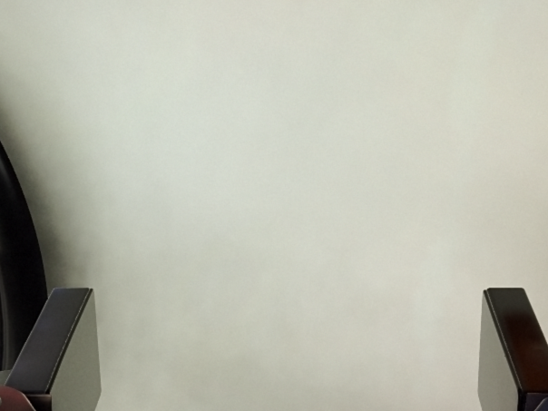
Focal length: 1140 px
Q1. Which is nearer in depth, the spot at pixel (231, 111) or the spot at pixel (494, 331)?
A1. the spot at pixel (494, 331)

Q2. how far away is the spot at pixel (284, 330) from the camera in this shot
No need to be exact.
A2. approx. 36 centimeters

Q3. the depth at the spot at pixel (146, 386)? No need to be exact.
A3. approx. 38 centimeters

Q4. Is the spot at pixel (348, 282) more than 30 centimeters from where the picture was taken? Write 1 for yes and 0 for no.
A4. 1

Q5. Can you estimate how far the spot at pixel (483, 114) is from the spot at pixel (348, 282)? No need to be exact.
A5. approx. 7 centimeters

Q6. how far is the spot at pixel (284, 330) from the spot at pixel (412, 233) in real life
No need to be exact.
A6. approx. 5 centimeters

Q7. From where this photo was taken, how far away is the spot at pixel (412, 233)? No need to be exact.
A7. approx. 34 centimeters

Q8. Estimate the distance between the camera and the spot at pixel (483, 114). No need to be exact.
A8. approx. 33 centimeters

